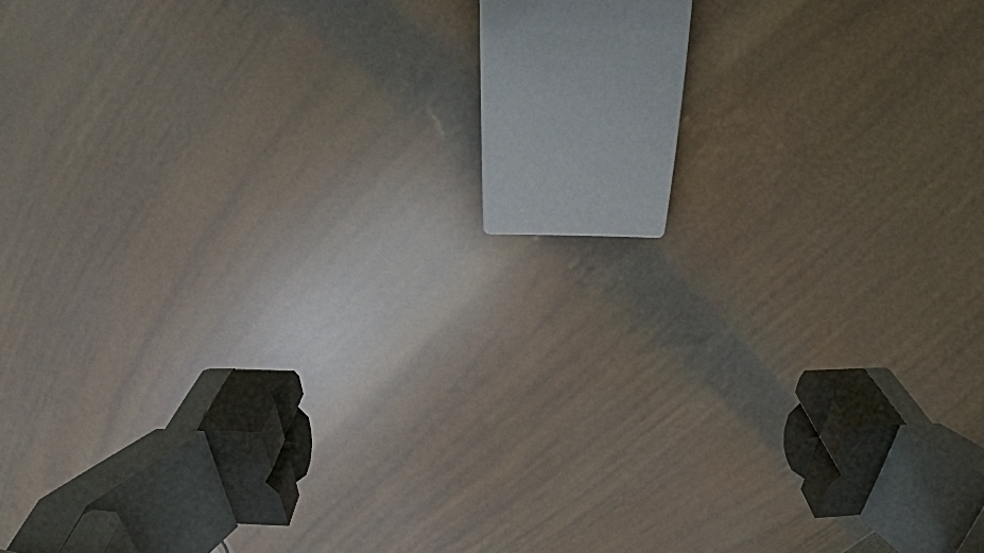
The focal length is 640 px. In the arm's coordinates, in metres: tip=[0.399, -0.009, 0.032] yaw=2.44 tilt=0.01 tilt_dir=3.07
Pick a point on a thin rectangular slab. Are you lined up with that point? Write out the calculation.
Thin rectangular slab: pixel (542, 47)
Spot straight below the gripper: (531, 211)
Offset right in the picture: about 0.002 m
Offset up in the picture: about 0.045 m
Picture right, in the arm's axes = (cos(yaw), sin(yaw)) = (cos(2.44), sin(2.44)) = (-0.764, 0.645)
Picture up, in the arm's axes = (-sin(yaw), cos(yaw)) = (-0.645, -0.764)
Move = offset right * picture right + offset up * picture up = 0.002 * (-0.764, 0.645) + 0.045 * (-0.645, -0.764) = (-0.031, -0.033) m
Target = tip + move = (0.399, -0.009) + (-0.031, -0.033) = (0.368, -0.042) m
Length of the move = sqrt((-0.031)^2 + (-0.033)^2) = 0.045 m
Lined up (within 0.02 m)? 0.045 >= 0.02, so no
